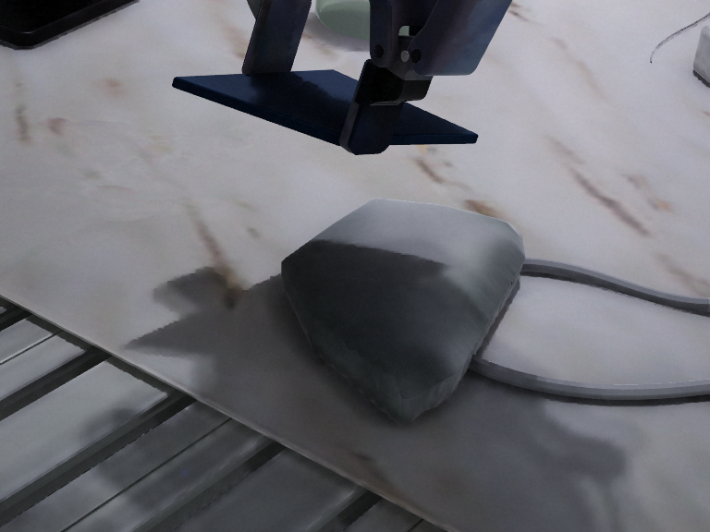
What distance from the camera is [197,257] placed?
2.318 feet

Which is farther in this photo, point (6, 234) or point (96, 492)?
point (6, 234)

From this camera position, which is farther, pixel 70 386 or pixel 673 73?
pixel 673 73

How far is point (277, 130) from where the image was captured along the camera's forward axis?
82.2cm

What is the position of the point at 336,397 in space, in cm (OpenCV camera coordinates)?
(-0.8, 5.2, 62.7)

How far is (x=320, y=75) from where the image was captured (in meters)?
0.671

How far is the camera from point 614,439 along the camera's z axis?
622 millimetres

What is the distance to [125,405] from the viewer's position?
2.021ft

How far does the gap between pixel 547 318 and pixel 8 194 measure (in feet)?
0.841

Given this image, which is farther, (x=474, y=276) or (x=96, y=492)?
(x=474, y=276)

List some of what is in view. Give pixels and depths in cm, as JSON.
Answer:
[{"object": "blue notebook", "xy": [305, 96], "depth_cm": 64.1}, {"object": "grey faceted block", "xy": [373, 303], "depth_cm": 64.7}]

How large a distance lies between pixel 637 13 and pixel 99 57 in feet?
1.173

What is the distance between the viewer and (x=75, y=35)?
89.8 centimetres

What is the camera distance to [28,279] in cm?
67.7

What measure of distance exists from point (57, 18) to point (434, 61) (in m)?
0.379

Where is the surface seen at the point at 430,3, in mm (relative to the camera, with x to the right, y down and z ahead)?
(29, -100, 600)

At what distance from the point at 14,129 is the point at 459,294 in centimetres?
26.3

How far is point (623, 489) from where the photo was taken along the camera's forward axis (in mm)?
596
